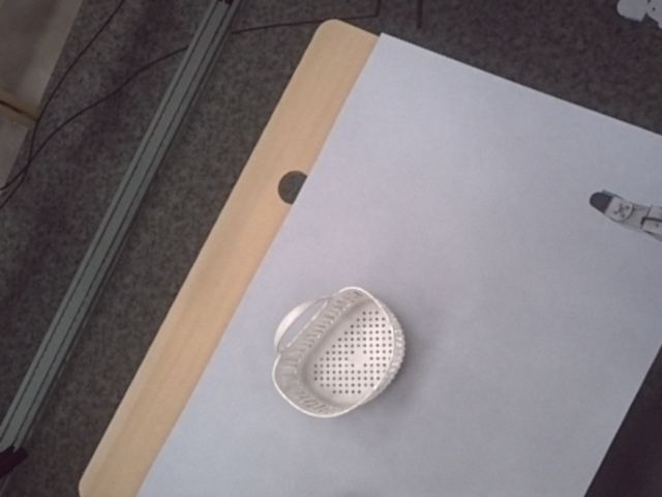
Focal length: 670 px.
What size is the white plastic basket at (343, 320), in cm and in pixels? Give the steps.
Physical span ≈ 16.6 cm
Edge pixels: (274, 383), (397, 321)
Span in pixels = √((397 - 274)² + (383 - 321)²) = 138 px
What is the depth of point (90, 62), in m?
1.937
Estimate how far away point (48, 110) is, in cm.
195.1
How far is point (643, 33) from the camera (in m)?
1.518
